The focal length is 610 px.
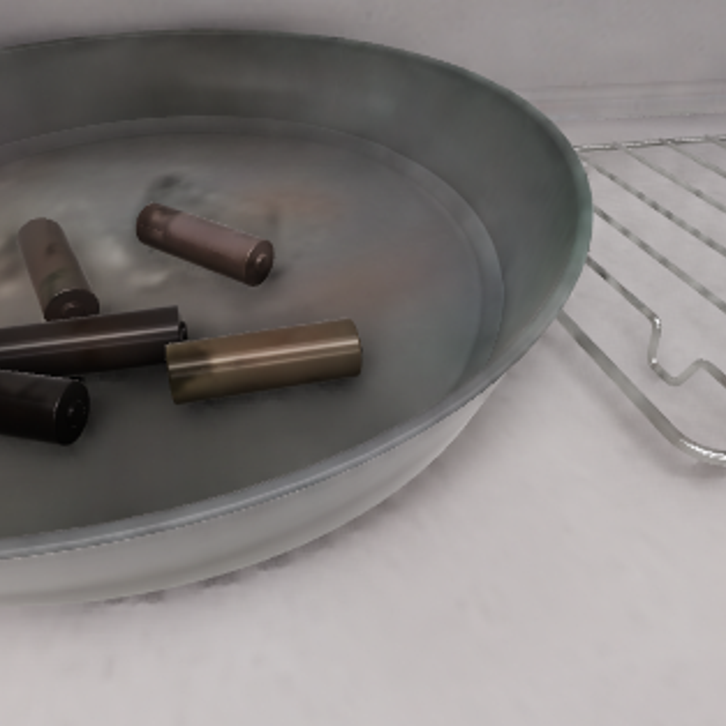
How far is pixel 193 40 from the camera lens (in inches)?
9.61

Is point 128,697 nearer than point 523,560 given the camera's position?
Yes

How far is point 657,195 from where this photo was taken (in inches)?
10.25

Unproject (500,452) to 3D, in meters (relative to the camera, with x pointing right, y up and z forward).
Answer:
(0.030, -0.020, 0.147)

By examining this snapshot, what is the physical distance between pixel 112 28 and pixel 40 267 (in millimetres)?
149

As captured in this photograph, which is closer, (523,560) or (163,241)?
(523,560)

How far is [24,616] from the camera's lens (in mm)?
105

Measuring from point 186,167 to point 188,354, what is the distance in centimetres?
12.8

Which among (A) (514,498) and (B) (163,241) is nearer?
(A) (514,498)

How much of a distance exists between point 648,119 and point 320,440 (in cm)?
29.3

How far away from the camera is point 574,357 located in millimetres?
176

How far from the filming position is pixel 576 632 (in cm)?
11.7

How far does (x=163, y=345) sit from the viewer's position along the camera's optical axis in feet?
0.448

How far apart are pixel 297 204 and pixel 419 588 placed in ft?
0.444

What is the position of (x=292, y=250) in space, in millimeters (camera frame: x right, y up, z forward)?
(-23, 35, 185)

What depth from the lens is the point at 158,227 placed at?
0.171 meters

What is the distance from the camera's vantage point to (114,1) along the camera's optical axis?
23.4cm

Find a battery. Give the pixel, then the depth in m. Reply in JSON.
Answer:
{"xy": [183, 230], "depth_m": 0.168}
